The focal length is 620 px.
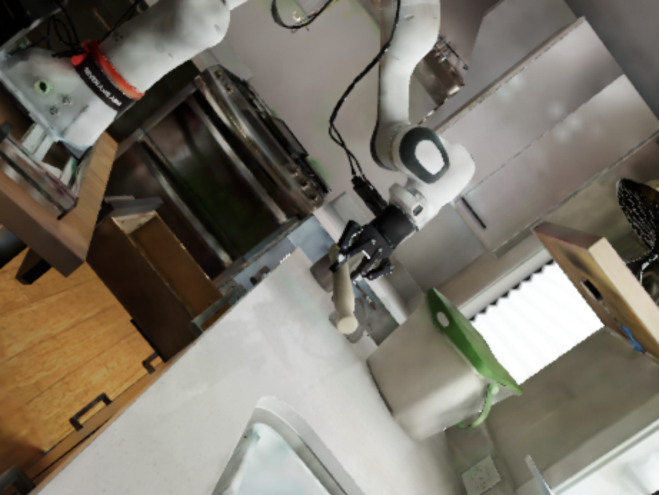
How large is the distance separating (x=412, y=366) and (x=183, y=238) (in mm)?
1662

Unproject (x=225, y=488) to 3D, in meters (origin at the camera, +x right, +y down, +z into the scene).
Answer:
(-0.100, 0.232, 0.595)

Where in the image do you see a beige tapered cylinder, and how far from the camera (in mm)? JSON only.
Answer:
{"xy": [339, 291], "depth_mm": 1148}

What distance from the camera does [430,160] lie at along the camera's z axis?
1.185 metres

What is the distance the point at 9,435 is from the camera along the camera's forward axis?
1.641 metres

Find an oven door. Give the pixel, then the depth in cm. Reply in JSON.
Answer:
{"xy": [253, 211], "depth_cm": 266.3}

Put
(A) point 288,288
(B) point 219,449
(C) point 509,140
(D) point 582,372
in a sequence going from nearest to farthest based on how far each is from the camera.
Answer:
(B) point 219,449
(A) point 288,288
(D) point 582,372
(C) point 509,140

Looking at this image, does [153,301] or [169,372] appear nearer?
[169,372]

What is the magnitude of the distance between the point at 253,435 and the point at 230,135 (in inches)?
80.85

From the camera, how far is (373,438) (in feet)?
3.381

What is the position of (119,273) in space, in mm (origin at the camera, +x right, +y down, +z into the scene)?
(-447, 56, 1324)

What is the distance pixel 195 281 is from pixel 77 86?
61.3 cm

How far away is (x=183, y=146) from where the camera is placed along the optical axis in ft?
8.653

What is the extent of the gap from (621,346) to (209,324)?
3.260 ft

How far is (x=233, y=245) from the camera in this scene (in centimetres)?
268.8

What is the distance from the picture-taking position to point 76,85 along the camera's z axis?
1.096 m

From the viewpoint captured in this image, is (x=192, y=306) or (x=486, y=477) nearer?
(x=486, y=477)

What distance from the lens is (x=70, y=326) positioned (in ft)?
7.284

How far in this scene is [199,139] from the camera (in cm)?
263.0

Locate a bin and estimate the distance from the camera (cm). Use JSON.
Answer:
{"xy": [415, 362], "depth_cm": 126.5}
